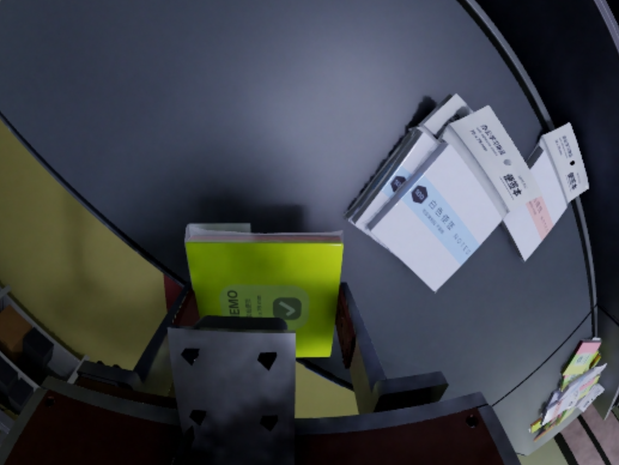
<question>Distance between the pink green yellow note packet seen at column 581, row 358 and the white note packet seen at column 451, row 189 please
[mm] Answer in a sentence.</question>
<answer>Measured in 3D, the distance from the pink green yellow note packet seen at column 581, row 358 to the white note packet seen at column 451, row 189 is 533 mm.</answer>
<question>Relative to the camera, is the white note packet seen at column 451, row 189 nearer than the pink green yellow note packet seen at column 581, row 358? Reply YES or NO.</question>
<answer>YES</answer>
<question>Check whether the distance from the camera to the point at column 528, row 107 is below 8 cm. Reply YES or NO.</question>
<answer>NO</answer>
